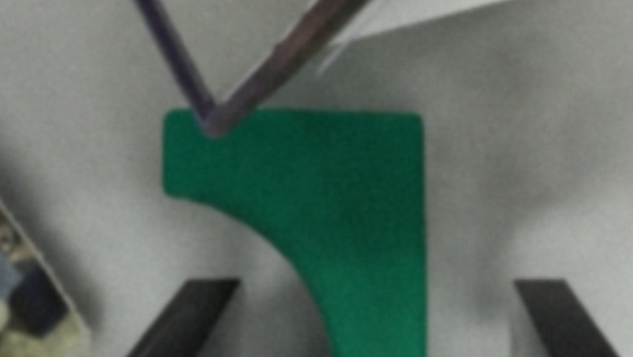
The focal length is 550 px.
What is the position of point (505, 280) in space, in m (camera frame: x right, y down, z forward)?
(0.032, 0.016, 0.089)

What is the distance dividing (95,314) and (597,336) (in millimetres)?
76

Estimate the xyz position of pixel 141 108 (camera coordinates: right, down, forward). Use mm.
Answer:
(-28, -13, 96)

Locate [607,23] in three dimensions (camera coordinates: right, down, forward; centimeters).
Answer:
(5.0, -2.6, 8.3)

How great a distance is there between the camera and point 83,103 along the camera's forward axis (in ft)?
0.320

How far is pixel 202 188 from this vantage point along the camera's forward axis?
2.52 inches

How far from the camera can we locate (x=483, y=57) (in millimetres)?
87

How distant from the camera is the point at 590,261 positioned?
0.286 ft

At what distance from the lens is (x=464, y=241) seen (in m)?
0.090

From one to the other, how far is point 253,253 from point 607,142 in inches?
2.39

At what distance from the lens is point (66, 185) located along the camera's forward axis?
0.324 ft

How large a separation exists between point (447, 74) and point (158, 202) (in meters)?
0.052

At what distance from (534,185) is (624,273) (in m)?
0.020

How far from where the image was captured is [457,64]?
0.288ft

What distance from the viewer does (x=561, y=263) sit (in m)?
0.088

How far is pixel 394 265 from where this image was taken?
2.42 inches
